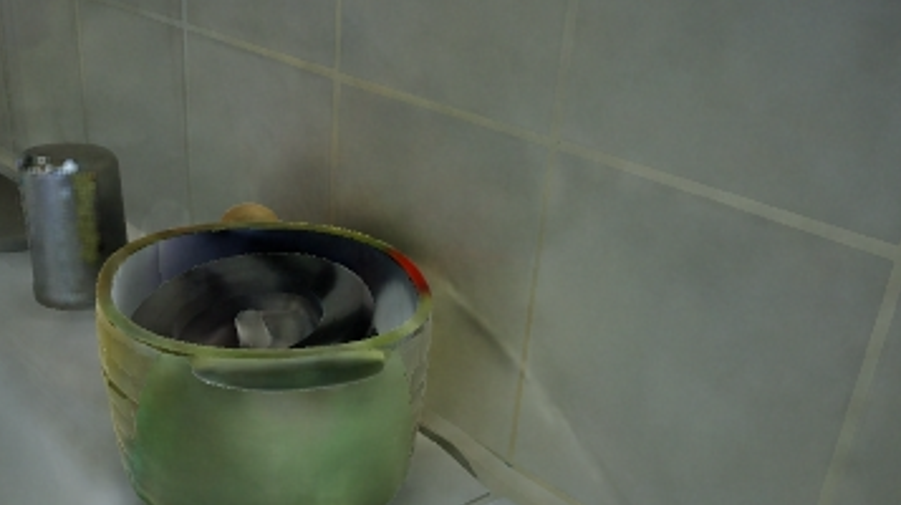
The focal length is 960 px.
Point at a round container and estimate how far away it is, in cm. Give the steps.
Position in the image: (235, 455)
Edges: (101, 368), (425, 368)
Apparent size = 425 - 101 = 324 px
True size ≈ 9.5 cm
Distance = focal length * true size / apparent size = 960 * 9.5 / 324 = 28.1 cm
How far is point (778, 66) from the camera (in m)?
0.233
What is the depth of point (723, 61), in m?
0.243
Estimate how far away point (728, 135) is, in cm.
24.7
